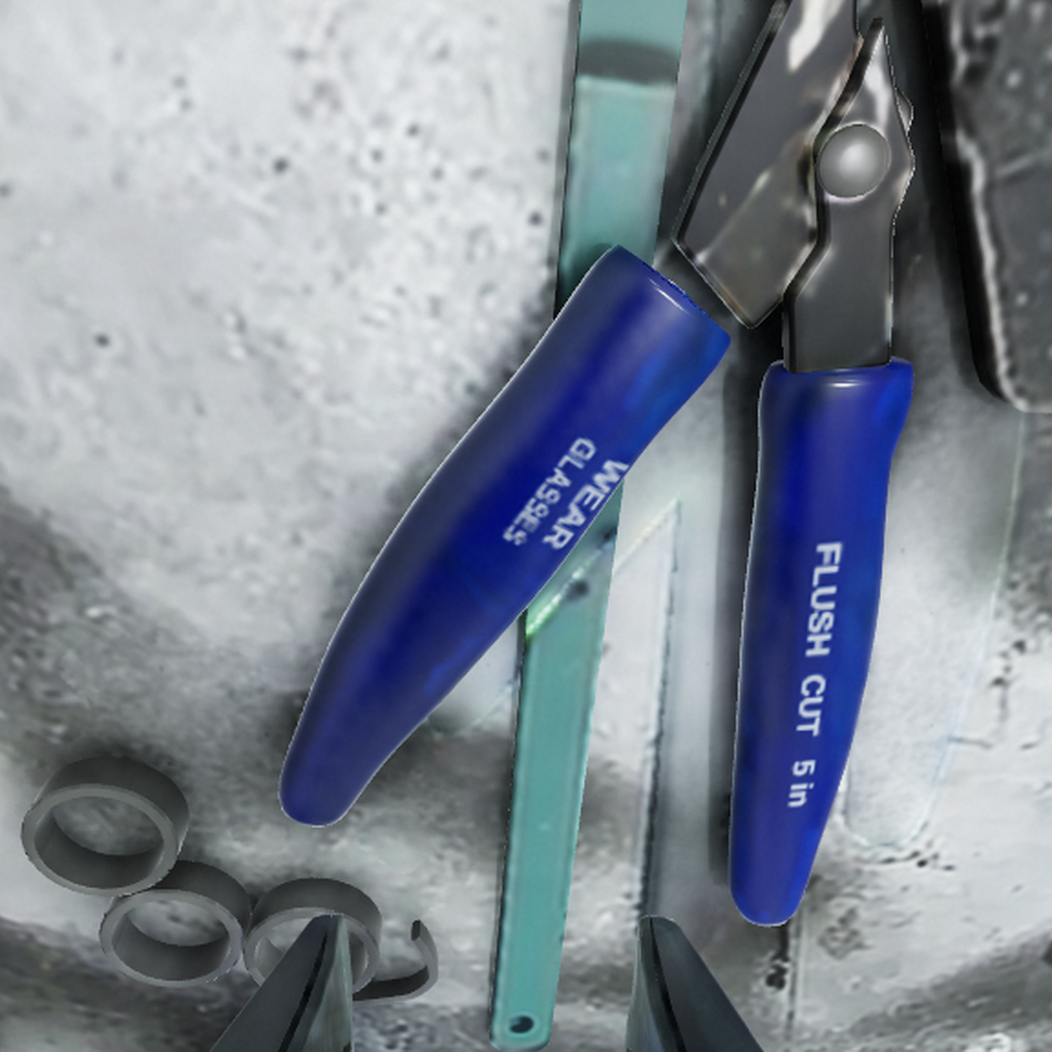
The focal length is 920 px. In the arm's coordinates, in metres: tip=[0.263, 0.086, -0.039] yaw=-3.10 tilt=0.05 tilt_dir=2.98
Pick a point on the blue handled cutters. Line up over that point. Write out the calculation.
Blue handled cutters: pixel (788, 170)
Where the gripper would land: (478, 722)
Gap right in the image ~ 0.035 m
Gap up in the image ~ 0.078 m
Image right, in the arm's axes = (cos(yaw), sin(yaw)) = (cos(-3.10), sin(-3.10)) = (-0.999, -0.042)
Image up, in the arm's axes = (-sin(yaw), cos(yaw)) = (0.042, -0.999)
Move = gap right * image right + gap up * image up = 0.035 * (-0.999, -0.042) + 0.078 * (0.042, -0.999) = (-0.032, -0.079) m
Goal = tip + move = (0.263, 0.086) + (-0.032, -0.079) = (0.231, 0.007) m
Distance to move = sqrt((-0.032)**2 + (-0.079)**2) = 0.085 m
Lined up before the move (within 0.02 m)? 0.085 >= 0.02, so no
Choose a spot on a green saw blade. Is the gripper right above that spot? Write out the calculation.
Green saw blade: pixel (528, 888)
Where the gripper would land: (478, 722)
Gap right in the image ~ 0.008 m
Gap up in the image ~ -0.032 m
Image right, in the arm's axes = (cos(yaw), sin(yaw)) = (cos(-3.10), sin(-3.10)) = (-0.999, -0.042)
Image up, in the arm's axes = (-sin(yaw), cos(yaw)) = (0.042, -0.999)
Move = gap right * image right + gap up * image up = 0.008 * (-0.999, -0.042) + (-0.032) * (0.042, -0.999) = (-0.009, 0.032) m
Goal = tip + move = (0.263, 0.086) + (-0.009, 0.032) = (0.254, 0.118) m
Distance to move = sqrt((-0.009)**2 + 0.032**2) = 0.033 m
Lined up (within 0.02 m)? 0.033 >= 0.02, so no
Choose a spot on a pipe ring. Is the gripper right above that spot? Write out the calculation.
Pipe ring: pixel (123, 873)
Where the gripper would land: (478, 722)
Gap right in the image ~ -0.055 m
Gap up in the image ~ -0.024 m
Image right, in the arm's axes = (cos(yaw), sin(yaw)) = (cos(-3.10), sin(-3.10)) = (-0.999, -0.042)
Image up, in the arm's axes = (-sin(yaw), cos(yaw)) = (0.042, -0.999)
Move = gap right * image right + gap up * image up = -0.055 * (-0.999, -0.042) + (-0.024) * (0.042, -0.999) = (0.054, 0.026) m
Goal = tip + move = (0.263, 0.086) + (0.054, 0.026) = (0.317, 0.112) m
Distance to move = sqrt(0.054**2 + 0.026**2) = 0.060 m
Lined up (within 0.02 m)? 0.060 >= 0.02, so no
